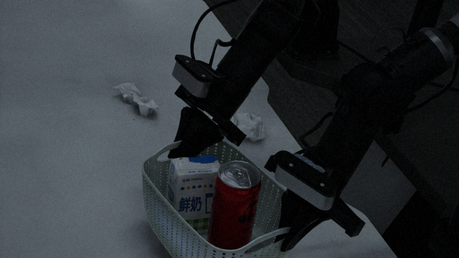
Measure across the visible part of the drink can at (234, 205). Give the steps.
Actual span ≈ 5.6 cm
Endpoints: (212, 201), (256, 209)
Span in pixels = sqrt((256 - 212)^2 + (209 - 201)^2) = 45 px
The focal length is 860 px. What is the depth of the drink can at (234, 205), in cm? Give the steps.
Distance from the camera = focal length * actual span / span in pixels = 860 * 5.6 / 45 = 107.0 cm
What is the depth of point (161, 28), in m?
1.766
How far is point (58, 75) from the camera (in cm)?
154.5
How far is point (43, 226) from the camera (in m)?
1.195
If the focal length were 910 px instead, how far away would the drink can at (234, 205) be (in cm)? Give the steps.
Distance from the camera = focal length * actual span / span in pixels = 910 * 5.6 / 45 = 113.2 cm
